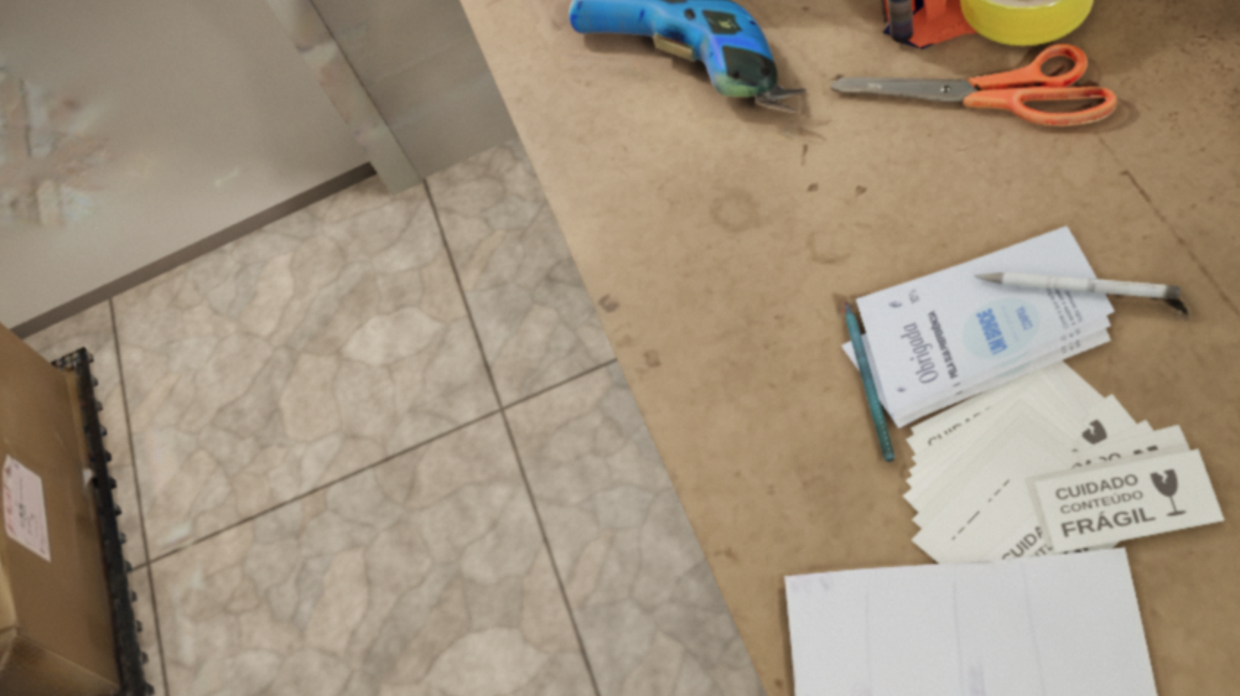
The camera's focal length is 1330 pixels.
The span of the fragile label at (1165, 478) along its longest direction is 10.2 cm.
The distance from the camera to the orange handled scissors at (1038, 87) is 99.8 cm.
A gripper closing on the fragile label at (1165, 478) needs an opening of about 4.8 cm.
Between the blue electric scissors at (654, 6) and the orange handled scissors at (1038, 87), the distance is 31.2 cm.
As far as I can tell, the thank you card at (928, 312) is 92.0 cm from the camera.
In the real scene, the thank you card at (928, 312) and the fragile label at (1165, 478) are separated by 19.0 cm, point to point.
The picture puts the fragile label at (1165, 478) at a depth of 82.8 cm.
